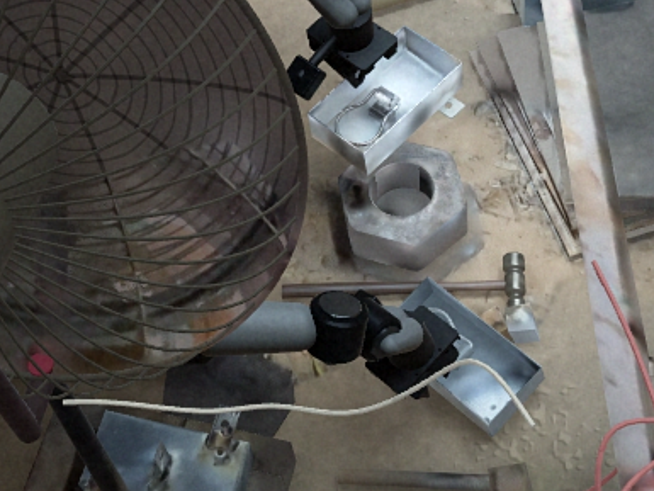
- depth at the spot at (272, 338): 4.5 ft
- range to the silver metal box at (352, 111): 5.6 ft
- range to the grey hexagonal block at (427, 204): 5.9 ft
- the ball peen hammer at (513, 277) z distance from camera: 5.6 ft
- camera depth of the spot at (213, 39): 2.9 ft
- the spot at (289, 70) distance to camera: 5.2 ft
